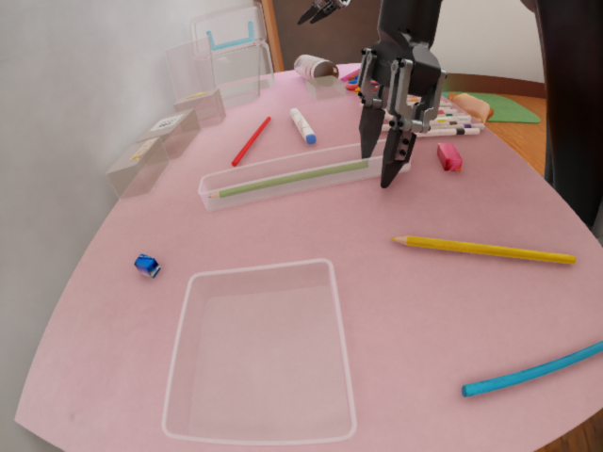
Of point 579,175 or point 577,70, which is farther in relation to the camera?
point 579,175

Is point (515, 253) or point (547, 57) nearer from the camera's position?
point (515, 253)

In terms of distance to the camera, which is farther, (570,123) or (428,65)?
(570,123)

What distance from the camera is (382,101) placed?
25.5 cm

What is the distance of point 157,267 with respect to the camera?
0.22m

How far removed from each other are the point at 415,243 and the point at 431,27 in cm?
17.2

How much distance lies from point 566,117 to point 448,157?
0.28 meters

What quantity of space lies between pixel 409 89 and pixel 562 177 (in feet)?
1.53

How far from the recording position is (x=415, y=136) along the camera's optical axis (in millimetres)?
210

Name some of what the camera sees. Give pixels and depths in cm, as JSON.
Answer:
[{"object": "clear plastic box", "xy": [239, 331], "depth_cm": 17.2}, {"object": "slim clear pencil case", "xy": [248, 184], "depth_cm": 26.3}, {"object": "light blue pencil", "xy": [484, 388], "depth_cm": 11.2}, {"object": "pink eraser", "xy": [444, 151], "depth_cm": 27.8}, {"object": "clear container", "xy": [193, 62], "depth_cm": 44.1}]

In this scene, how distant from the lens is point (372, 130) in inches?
10.67

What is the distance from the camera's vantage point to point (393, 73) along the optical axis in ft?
0.61

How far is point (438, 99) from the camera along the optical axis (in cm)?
18.5

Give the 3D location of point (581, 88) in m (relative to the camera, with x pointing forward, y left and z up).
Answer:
(0.221, -0.395, 0.195)

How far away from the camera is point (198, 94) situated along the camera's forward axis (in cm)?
46.4

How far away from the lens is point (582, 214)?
0.36 meters

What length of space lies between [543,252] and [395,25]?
21.2 cm

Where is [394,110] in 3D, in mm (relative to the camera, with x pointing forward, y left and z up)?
(198, -72, 89)
